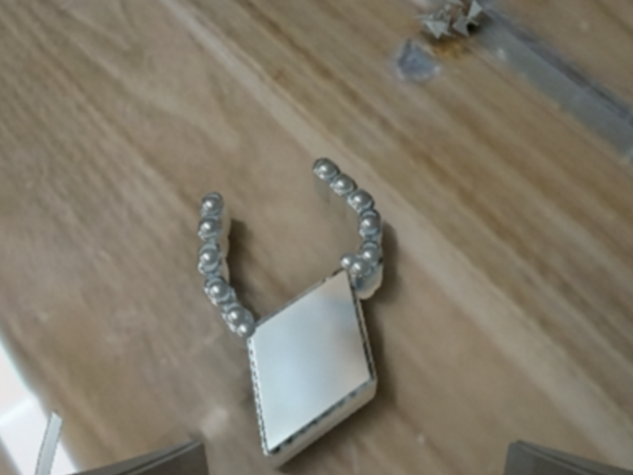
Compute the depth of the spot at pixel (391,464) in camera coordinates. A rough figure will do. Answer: roughly 7 inches
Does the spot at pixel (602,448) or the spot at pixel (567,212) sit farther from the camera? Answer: the spot at pixel (567,212)
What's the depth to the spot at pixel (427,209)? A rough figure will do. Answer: roughly 8 inches
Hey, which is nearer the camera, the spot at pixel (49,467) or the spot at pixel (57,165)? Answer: the spot at pixel (49,467)
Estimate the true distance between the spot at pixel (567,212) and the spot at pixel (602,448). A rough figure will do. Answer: roughly 3 inches
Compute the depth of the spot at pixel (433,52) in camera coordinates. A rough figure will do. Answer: roughly 10 inches
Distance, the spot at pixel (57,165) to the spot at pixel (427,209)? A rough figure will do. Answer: roughly 5 inches
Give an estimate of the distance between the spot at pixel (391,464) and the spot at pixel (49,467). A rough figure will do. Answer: roughly 3 inches
